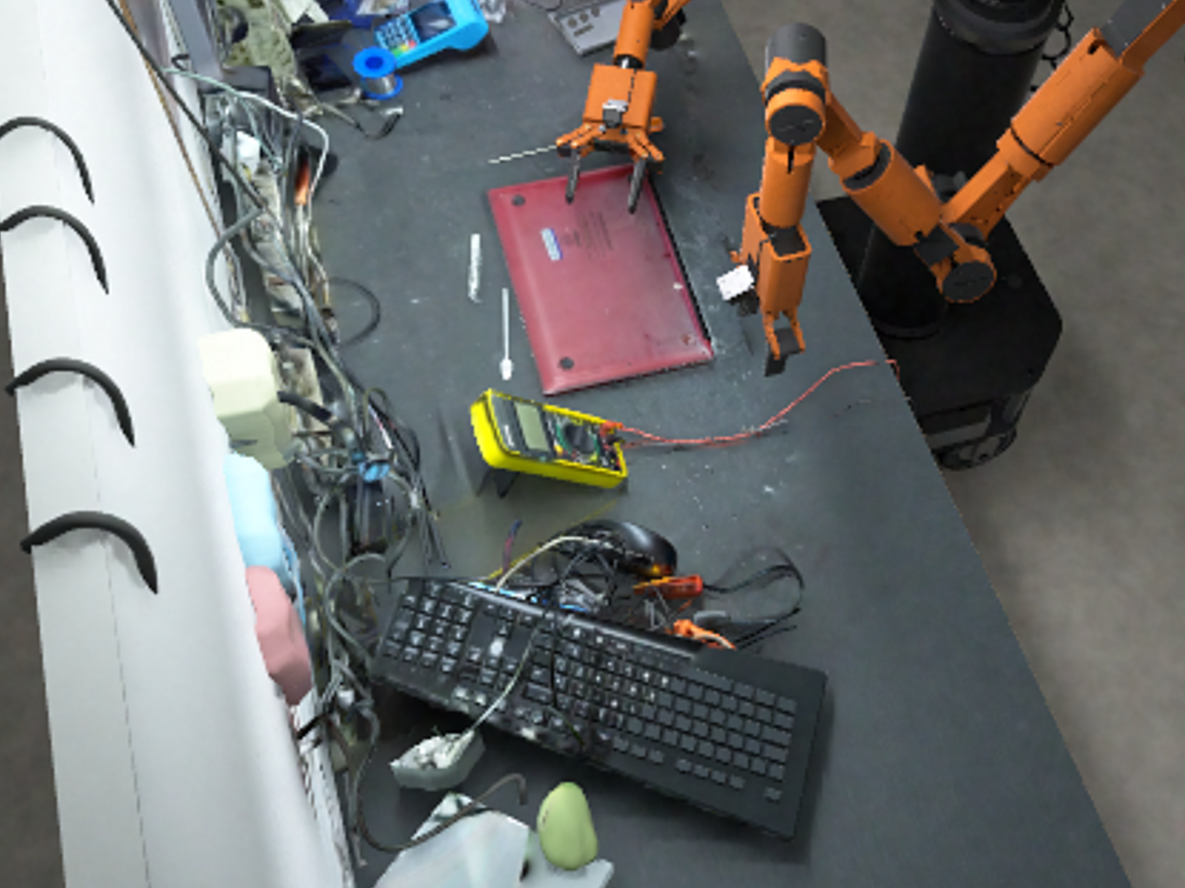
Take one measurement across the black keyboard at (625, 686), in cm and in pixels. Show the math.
Physical span: about 47.0 cm
Edge pixels: (397, 598), (810, 758)
Apparent span = sqrt((810 - 397)^2 + (758 - 598)^2) = 443 px
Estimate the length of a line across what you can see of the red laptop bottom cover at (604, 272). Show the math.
Physical span: about 21.7 cm
Edge pixels: (517, 297), (673, 253)
Apparent span = sqrt((673 - 517)^2 + (297 - 253)^2) = 162 px
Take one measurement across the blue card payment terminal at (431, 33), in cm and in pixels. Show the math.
Physical span: about 14.7 cm
Edge pixels: (391, 54), (482, 8)
Apparent span = sqrt((482 - 391)^2 + (54 - 8)^2) = 102 px
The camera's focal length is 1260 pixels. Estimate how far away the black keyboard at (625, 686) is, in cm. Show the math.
Distance from the camera = focal length * physical span / apparent span = 1260 * 47.0 / 443 = 133.7 cm
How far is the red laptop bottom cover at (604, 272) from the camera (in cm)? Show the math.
Distance from the camera = focal length * physical span / apparent span = 1260 * 21.7 / 162 = 168.8 cm
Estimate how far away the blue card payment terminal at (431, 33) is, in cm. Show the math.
Distance from the camera = focal length * physical span / apparent span = 1260 * 14.7 / 102 = 181.6 cm
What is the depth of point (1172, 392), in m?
2.59
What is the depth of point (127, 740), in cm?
64.1
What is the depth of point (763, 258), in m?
1.21
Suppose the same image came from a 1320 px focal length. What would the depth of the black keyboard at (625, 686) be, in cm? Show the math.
Distance from the camera = focal length * physical span / apparent span = 1320 * 47.0 / 443 = 140.0 cm
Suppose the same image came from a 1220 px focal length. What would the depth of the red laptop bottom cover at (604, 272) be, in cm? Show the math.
Distance from the camera = focal length * physical span / apparent span = 1220 * 21.7 / 162 = 163.4 cm
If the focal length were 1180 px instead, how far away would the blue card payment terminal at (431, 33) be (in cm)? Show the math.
Distance from the camera = focal length * physical span / apparent span = 1180 * 14.7 / 102 = 170.1 cm
